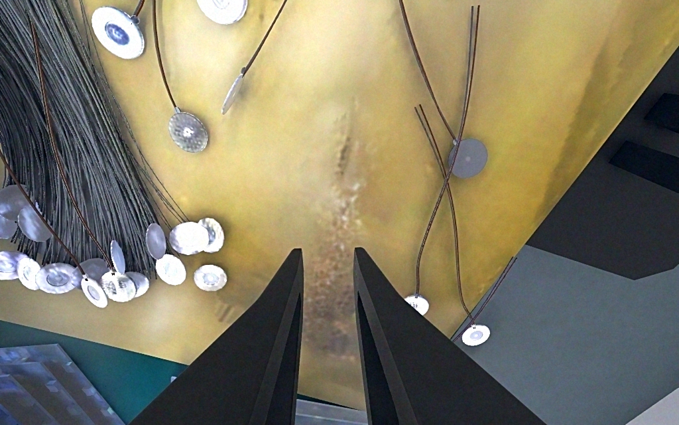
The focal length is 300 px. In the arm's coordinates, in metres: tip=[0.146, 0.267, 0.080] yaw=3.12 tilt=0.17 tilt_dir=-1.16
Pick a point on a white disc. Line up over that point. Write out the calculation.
White disc: pixel (413, 301)
Spot straight below the gripper: (332, 216)
Offset right in the image ≈ 0.042 m
Offset up in the image ≈ -0.048 m
Image right, in the arm's axes = (cos(yaw), sin(yaw)) = (cos(3.12), sin(3.12)) = (-1.000, 0.022)
Image up, in the arm's axes = (-sin(yaw), cos(yaw)) = (-0.022, -1.000)
Move = offset right · image right + offset up · image up = 0.042 · (-1.000, 0.022) + (-0.048) · (-0.022, -1.000) = (-0.041, 0.049) m
New position = tip + move = (0.146, 0.267) + (-0.041, 0.049) = (0.105, 0.316) m
Distance to move = √((-0.041)² + 0.049²) = 0.064 m
Lined up before the move (within 0.02 m)? 0.064 ≥ 0.02, so no
